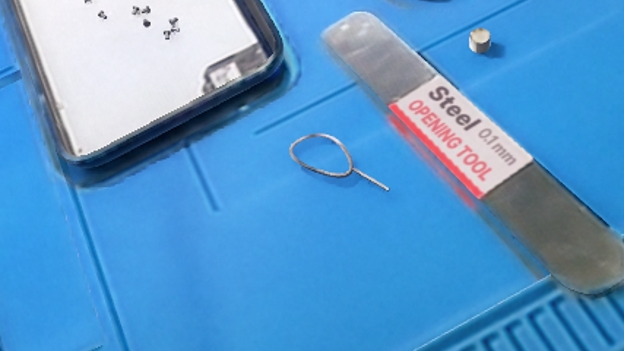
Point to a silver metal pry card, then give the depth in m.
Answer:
(585, 250), 0.186 m

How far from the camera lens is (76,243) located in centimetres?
21.8

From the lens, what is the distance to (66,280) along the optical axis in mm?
216

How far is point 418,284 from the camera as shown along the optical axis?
0.639ft

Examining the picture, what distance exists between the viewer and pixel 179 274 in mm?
210

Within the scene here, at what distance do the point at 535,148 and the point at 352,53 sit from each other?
65mm

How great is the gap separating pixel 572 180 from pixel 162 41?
13.8 centimetres

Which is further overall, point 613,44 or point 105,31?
point 105,31

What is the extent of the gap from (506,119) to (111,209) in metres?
0.119

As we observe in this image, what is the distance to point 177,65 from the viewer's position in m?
0.244

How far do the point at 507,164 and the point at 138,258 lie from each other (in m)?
0.107

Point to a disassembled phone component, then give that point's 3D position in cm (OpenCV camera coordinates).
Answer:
[158, 85], at (-4.9, -2.9, 24.1)

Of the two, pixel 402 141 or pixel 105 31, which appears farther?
pixel 105 31

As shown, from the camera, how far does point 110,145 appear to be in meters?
0.225

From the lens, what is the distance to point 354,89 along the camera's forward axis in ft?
0.754

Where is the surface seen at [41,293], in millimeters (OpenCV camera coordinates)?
(-77, 33, 216)

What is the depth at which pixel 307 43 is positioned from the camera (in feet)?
0.796

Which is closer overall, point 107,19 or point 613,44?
point 613,44

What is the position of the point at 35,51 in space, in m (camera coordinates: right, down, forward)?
(-0.094, -0.042, 0.257)
